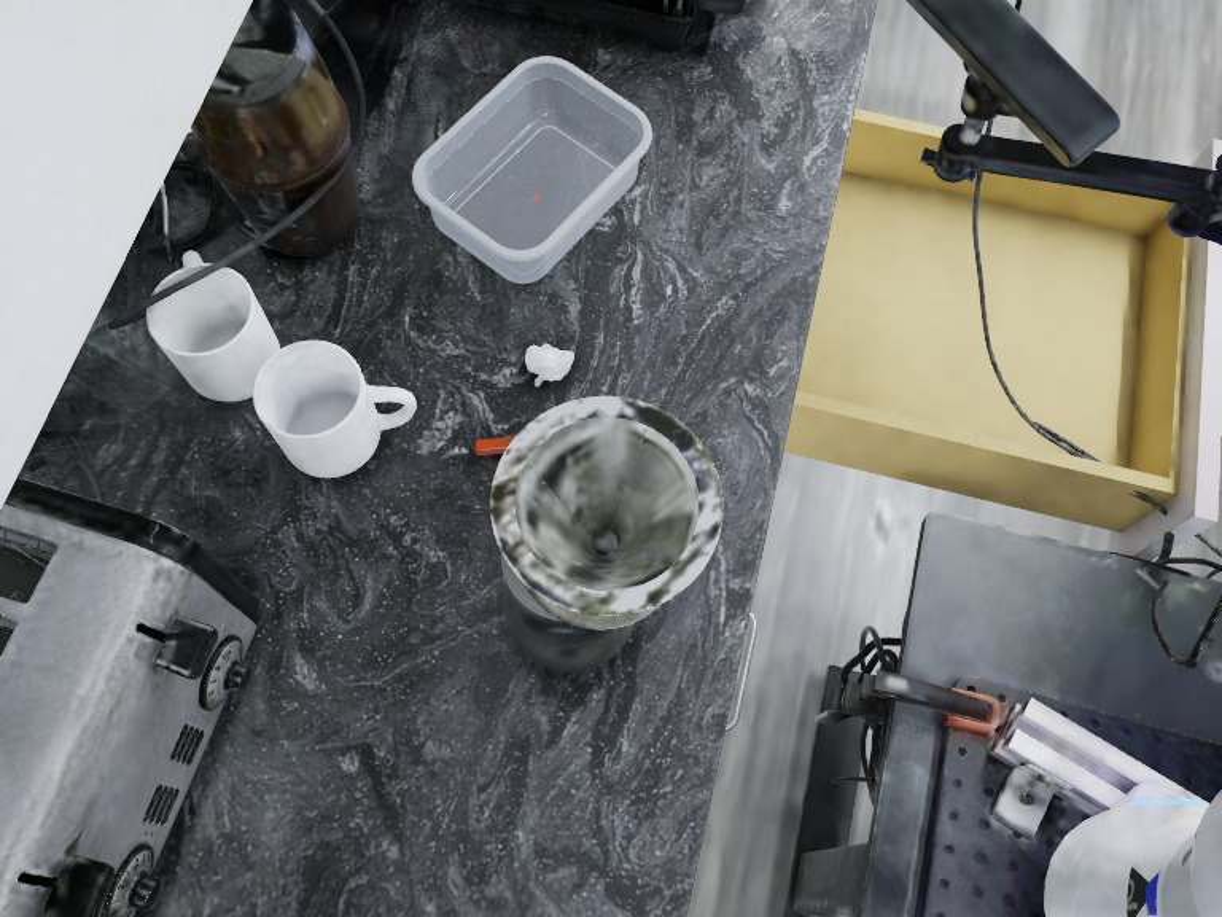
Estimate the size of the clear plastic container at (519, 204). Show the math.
Actual size ≈ 18.3 cm
Opposite edges: (456, 242), (607, 87)
Size in the image = √((607 − 456)² + (242 − 87)²) = 216 px
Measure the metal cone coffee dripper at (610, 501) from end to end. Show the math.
Actual size ≈ 12.2 cm
Opposite edges: (515, 574), (697, 437)
Size in the image = √((697 − 515)² + (574 − 437)²) = 228 px
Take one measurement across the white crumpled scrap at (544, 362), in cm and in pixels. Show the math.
Actual size ≈ 4.0 cm
Opposite edges: (528, 367), (574, 354)
Size in the image = √((574 − 528)² + (367 − 354)²) = 48 px
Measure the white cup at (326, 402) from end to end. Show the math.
Actual size ≈ 10.5 cm
Opposite edges: (275, 351), (373, 450)
Size in the image = √((373 − 275)² + (450 − 351)²) = 139 px
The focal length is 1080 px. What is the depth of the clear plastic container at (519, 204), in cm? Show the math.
Distance from the camera = focal length × actual size ÷ size in the image = 1080 × 18.3 ÷ 216 = 91.5 cm
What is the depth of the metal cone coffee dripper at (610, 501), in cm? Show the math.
Distance from the camera = focal length × actual size ÷ size in the image = 1080 × 12.2 ÷ 228 = 57.8 cm
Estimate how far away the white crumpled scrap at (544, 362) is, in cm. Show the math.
Distance from the camera = focal length × actual size ÷ size in the image = 1080 × 4.0 ÷ 48 = 90.0 cm
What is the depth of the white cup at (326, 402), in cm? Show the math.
Distance from the camera = focal length × actual size ÷ size in the image = 1080 × 10.5 ÷ 139 = 81.6 cm
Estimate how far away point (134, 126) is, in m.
0.37
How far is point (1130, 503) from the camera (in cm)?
97.4
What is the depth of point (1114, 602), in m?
0.94
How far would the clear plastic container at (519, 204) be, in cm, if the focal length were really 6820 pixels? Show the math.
Distance from the camera = focal length × actual size ÷ size in the image = 6820 × 18.3 ÷ 216 = 577.8 cm
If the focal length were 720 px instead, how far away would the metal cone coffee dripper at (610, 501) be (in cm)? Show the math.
Distance from the camera = focal length × actual size ÷ size in the image = 720 × 12.2 ÷ 228 = 38.5 cm
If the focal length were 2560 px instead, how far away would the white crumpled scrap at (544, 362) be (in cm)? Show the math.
Distance from the camera = focal length × actual size ÷ size in the image = 2560 × 4.0 ÷ 48 = 213.3 cm
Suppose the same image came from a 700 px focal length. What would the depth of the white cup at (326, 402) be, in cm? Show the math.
Distance from the camera = focal length × actual size ÷ size in the image = 700 × 10.5 ÷ 139 = 52.9 cm
